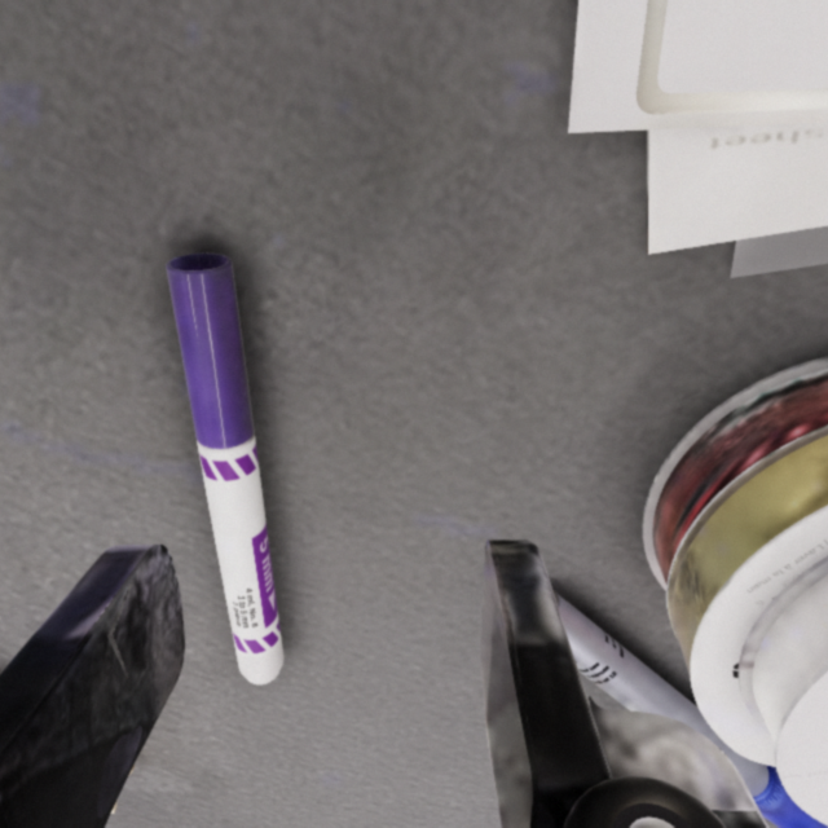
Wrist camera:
Prompt: how far r the fingers from the ribbon spool seen at (780, 493)
Measure in centimeters. Round it. Say it as you would aloud.
Response: Ten centimetres

Prompt: How far across, left or right, is the red ribbon spool seen at (732, 426) from the jaws? Measure in centimeters. Round it. Say it as you would aloud.
Response: Right: nine centimetres

Prompt: How far is the red ribbon spool seen at (732, 426) from me, looking through this camera? Measure in centimeters. Round it. Say it as you would aloud.
Response: Sixteen centimetres

Prompt: Find: distance between gripper tips and the spot at (573, 483). Measure in centimeters. Round it. Say it as you would aloud.
Response: Ten centimetres

Prompt: fingers -> the spot at (606, 663): lateral, vertical, depth? Measure in centimeters. Round it. Say it as you would aloud.
Response: Right: seven centimetres, down: eight centimetres, forward: eight centimetres

Prompt: Need the left-right offset of the spot at (691, 440) wrt the fingertips. Measure in centimeters. Round it. Say it as you would aloud.
Response: Right: eight centimetres

Prompt: The spot at (691, 440): still ahead of the fingertips after they advance 4 centimetres in the direction they face?
Response: Yes

